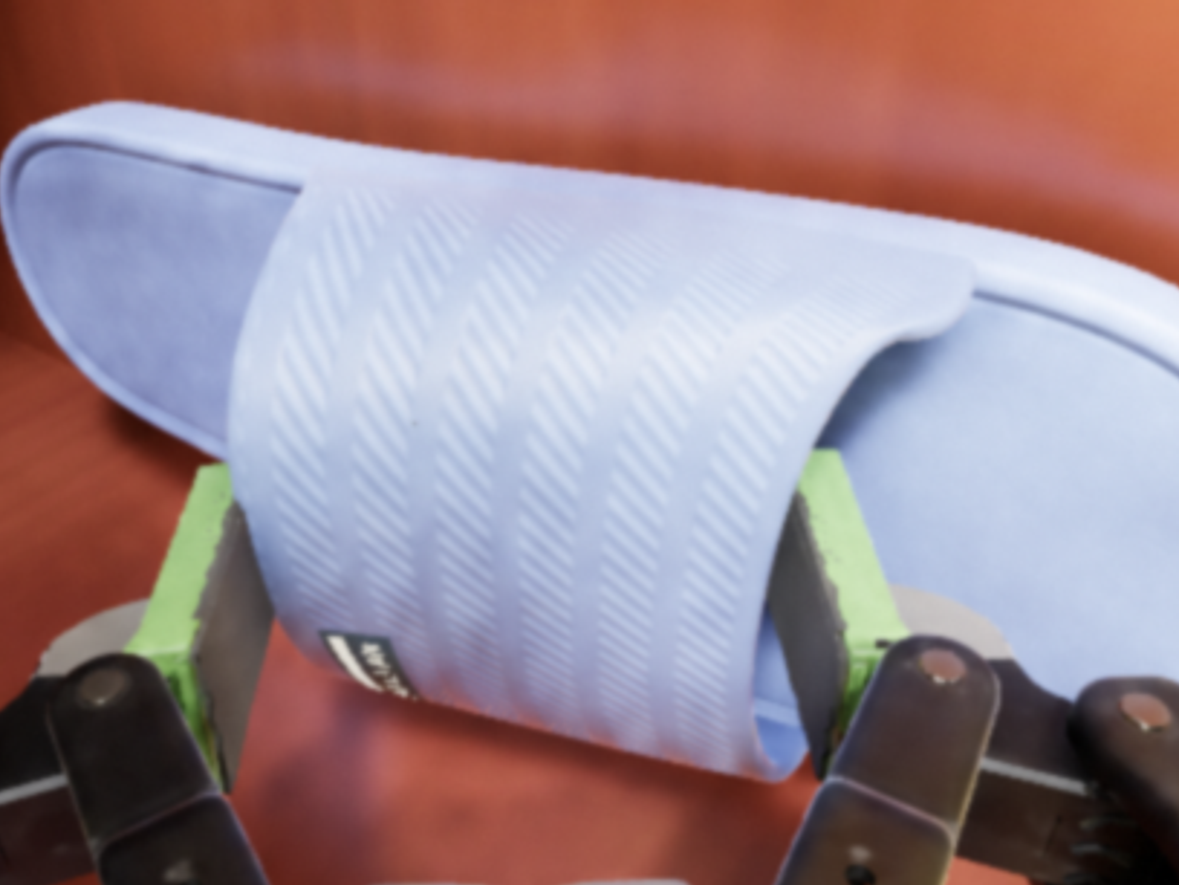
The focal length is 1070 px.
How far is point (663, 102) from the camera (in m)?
0.168
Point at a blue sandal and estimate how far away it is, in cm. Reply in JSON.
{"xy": [512, 423], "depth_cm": 13.0}
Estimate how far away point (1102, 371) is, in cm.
12.7
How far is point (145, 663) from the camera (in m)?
0.113
